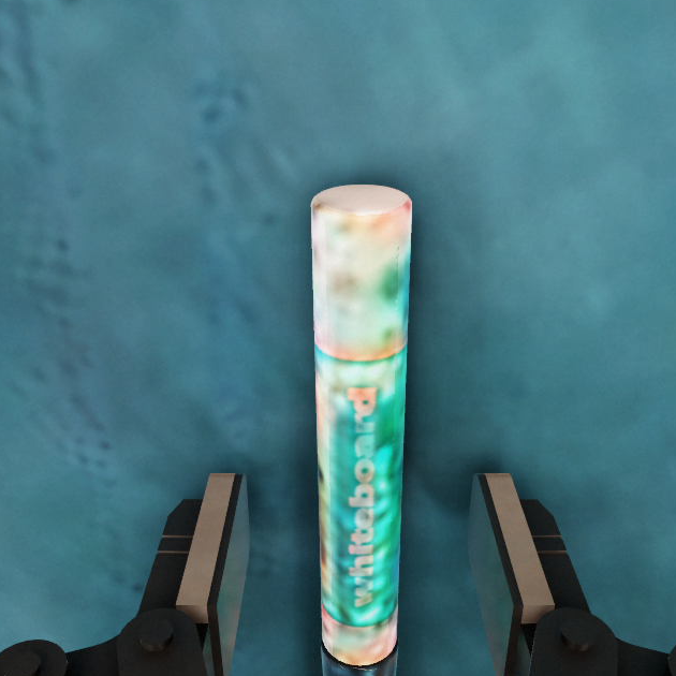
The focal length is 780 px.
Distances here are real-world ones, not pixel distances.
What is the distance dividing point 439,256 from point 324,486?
48mm

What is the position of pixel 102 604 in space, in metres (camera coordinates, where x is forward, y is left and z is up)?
(0.182, 0.055, -0.062)

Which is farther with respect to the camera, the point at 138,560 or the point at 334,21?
the point at 138,560

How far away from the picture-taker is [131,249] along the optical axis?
5.56 inches

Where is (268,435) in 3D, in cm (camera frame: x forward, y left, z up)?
(16.0, 1.4, -2.0)

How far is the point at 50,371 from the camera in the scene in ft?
0.502

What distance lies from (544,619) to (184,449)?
78 mm

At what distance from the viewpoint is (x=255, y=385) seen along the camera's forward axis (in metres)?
0.155

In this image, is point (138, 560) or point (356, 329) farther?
point (138, 560)

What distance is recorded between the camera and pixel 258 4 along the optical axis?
122mm

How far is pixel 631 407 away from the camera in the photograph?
0.515 feet

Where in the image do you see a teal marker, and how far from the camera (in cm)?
(349, 306), 12.8 cm

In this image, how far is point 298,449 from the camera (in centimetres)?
16.2

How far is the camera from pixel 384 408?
0.453ft

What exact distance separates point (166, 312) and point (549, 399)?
77 mm

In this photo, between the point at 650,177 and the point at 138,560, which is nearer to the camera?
the point at 650,177

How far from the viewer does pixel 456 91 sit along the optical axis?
5.06 inches

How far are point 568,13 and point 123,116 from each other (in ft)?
0.241
